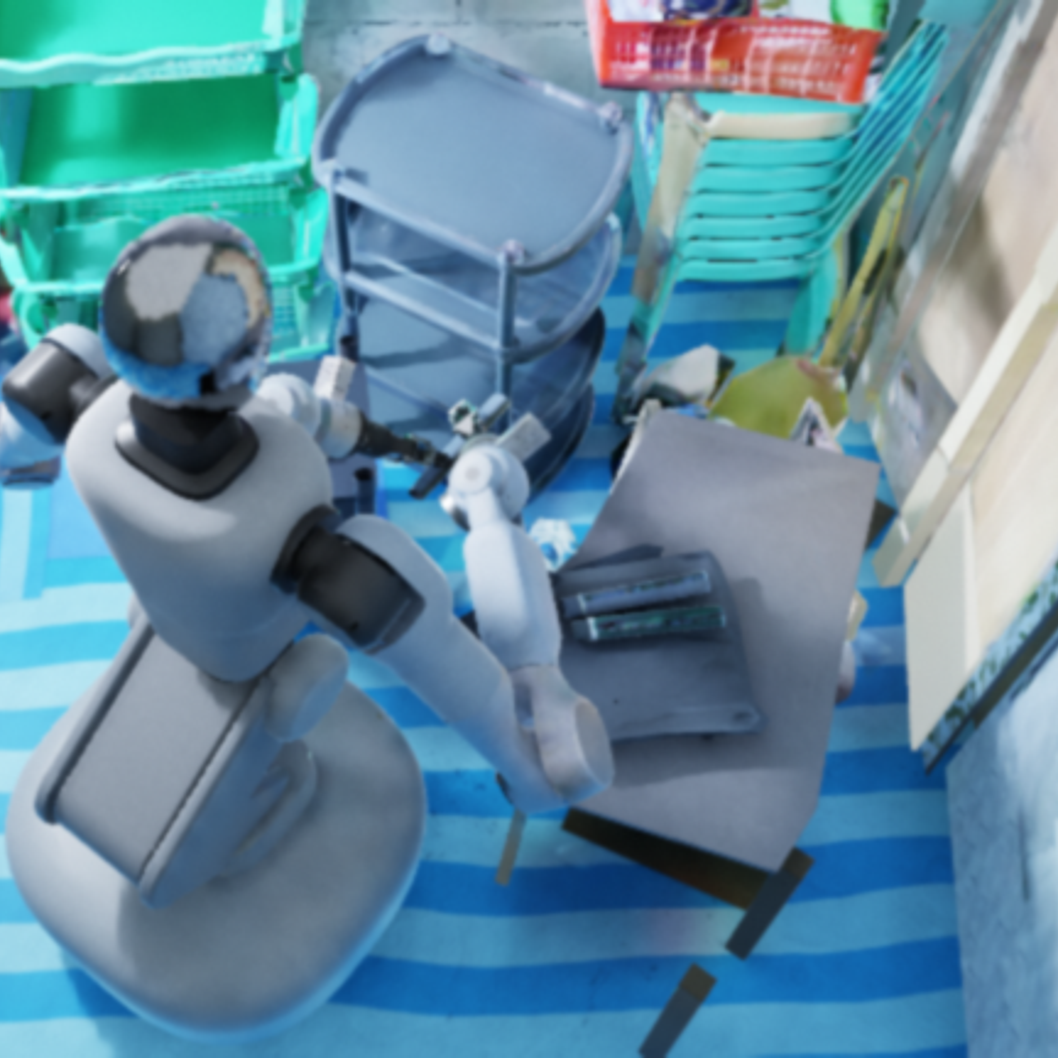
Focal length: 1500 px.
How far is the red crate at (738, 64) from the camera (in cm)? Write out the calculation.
True size ≈ 41.1 cm
Edges: (590, 38), (883, 59)
Size in the image = sqrt((883 - 590)^2 + (59 - 38)^2) = 294 px
Distance = focal length * true size / size in the image = 1500 * 41.1 / 294 = 209.7 cm
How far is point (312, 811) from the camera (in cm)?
212.2
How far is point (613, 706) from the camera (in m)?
1.991
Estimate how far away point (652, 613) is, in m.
2.032
